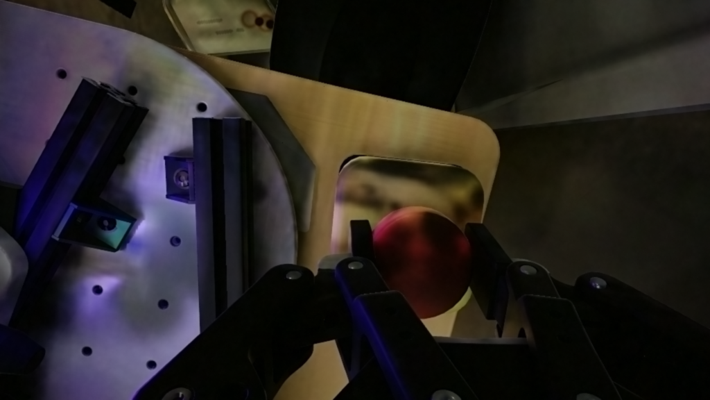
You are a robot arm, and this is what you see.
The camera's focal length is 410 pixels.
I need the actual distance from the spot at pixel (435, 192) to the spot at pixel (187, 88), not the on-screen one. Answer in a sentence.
That's roughly 6.0 in.
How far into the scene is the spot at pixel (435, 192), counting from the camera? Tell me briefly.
Looks like 7.3 in.
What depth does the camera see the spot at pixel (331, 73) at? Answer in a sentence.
The spot at pixel (331, 73) sits about 44.4 in away.
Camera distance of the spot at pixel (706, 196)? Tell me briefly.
Around 47.2 in.
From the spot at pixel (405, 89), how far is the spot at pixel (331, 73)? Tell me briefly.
Somewhere around 8.4 in.
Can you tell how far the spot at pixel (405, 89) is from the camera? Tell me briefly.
Approximately 44.7 in.
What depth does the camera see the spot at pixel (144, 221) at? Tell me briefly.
About 9.5 in.
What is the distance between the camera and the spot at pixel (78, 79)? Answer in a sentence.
It's about 9.1 in away.
